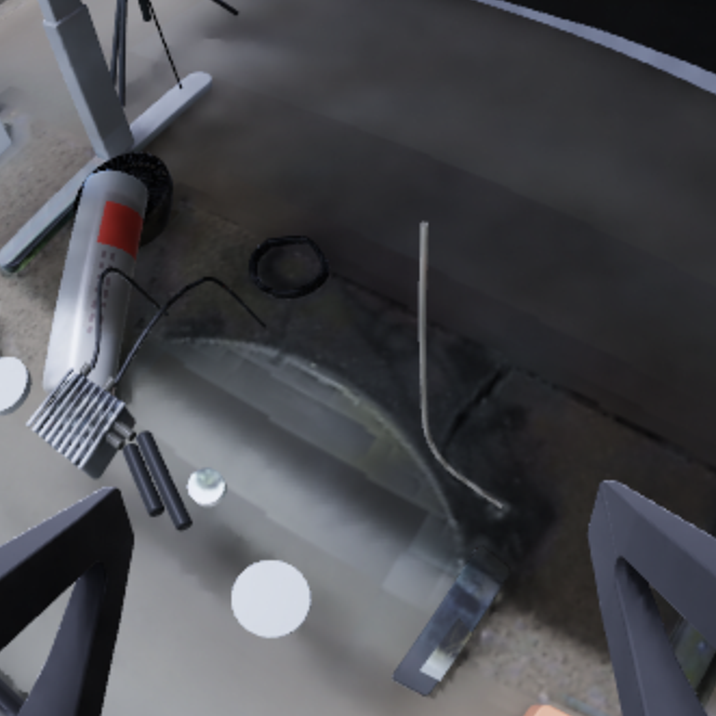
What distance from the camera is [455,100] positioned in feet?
4.42

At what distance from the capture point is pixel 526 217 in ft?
3.83

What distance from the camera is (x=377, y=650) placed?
0.80m

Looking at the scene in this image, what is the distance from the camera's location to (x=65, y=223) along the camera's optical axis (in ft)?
3.92

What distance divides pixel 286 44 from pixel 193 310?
83.3 cm

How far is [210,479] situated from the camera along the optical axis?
60.5cm

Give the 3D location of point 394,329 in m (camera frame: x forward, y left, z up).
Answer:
(1.051, -0.061, 0.046)

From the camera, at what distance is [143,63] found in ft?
4.88

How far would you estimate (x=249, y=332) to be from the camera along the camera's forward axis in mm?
1059

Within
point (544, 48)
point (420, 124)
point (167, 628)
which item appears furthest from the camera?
point (544, 48)

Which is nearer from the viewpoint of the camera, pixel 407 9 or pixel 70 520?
pixel 70 520

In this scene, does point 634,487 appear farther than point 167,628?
Yes

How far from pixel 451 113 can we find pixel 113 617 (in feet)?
4.52

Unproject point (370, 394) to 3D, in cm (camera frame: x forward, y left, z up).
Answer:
(99.4, -2.0, -5.7)

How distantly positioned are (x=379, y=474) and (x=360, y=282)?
0.35m

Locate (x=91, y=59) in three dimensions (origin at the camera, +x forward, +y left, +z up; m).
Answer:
(1.051, 0.510, 0.565)

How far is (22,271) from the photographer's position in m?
1.15

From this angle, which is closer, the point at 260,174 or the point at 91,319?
the point at 91,319

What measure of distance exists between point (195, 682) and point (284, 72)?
1307 millimetres

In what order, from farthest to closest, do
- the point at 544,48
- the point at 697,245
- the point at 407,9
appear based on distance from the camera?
the point at 407,9, the point at 544,48, the point at 697,245

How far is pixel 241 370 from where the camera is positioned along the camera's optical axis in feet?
3.35

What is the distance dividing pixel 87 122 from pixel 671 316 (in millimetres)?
1189

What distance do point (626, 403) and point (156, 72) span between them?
1.34 meters
